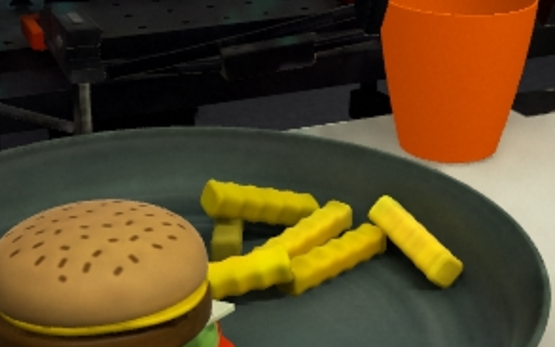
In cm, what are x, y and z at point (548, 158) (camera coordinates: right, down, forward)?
(13.7, -0.8, 57.7)

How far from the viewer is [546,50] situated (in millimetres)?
719

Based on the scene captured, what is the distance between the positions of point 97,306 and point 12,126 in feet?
0.941

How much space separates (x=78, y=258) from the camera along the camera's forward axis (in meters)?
0.332

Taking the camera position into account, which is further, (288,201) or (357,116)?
(357,116)

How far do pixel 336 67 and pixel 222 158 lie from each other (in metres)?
0.174

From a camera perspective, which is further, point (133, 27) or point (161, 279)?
point (133, 27)

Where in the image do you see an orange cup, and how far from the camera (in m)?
(440, 48), 0.535 m

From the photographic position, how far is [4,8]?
68.7cm

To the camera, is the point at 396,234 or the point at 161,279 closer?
the point at 161,279

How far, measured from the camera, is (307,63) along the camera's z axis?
2.054ft

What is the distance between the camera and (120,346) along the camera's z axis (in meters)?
0.331

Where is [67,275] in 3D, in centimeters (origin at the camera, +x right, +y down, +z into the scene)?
(-6.0, 2.9, 32.8)

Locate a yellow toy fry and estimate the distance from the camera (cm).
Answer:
(296, 209), 47.3 cm

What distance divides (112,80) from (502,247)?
0.269 metres

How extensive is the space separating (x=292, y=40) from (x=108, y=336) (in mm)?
321

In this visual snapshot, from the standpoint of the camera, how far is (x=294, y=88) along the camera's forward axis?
0.654 m

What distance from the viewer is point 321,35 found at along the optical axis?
0.689 m

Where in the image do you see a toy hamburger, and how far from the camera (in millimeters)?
[76, 275], 328 millimeters

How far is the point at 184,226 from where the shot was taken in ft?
1.171
